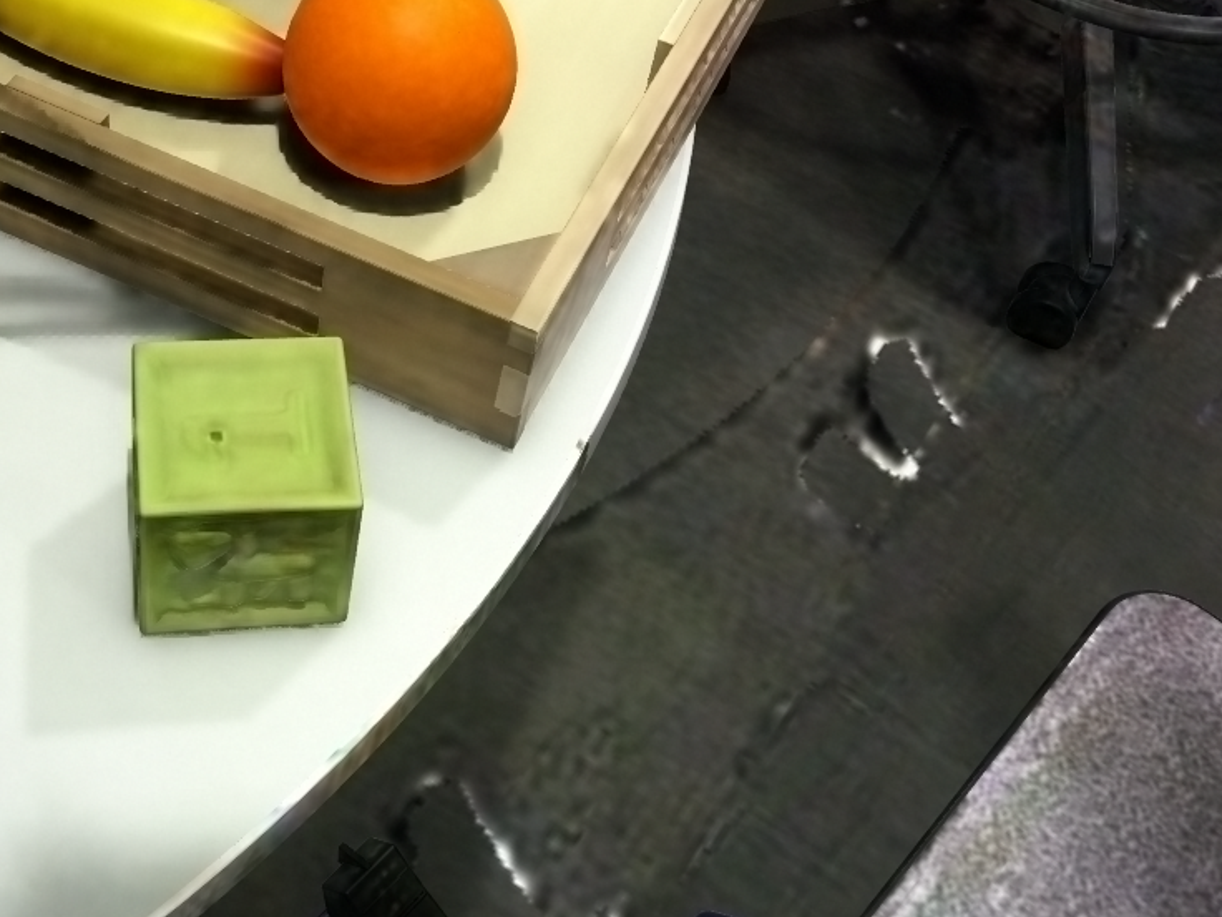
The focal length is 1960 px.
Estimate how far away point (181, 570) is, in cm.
48.1
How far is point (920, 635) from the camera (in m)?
1.431
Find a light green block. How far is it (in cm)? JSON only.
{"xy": [234, 502], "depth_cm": 46.6}
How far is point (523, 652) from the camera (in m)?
1.364
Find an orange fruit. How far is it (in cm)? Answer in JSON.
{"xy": [354, 53], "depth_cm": 56.3}
